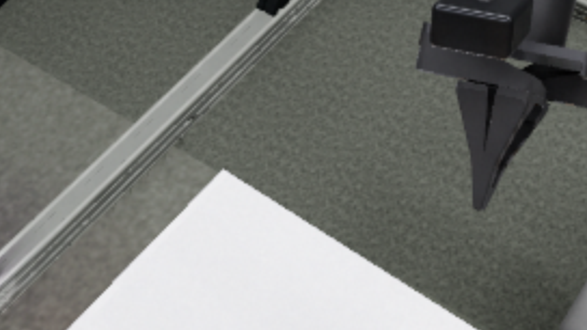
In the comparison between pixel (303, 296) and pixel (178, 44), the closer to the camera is pixel (303, 296).
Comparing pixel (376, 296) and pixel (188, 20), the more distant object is pixel (188, 20).
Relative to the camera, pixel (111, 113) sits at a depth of 1.5 m.
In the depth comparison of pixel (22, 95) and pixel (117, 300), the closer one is pixel (117, 300).
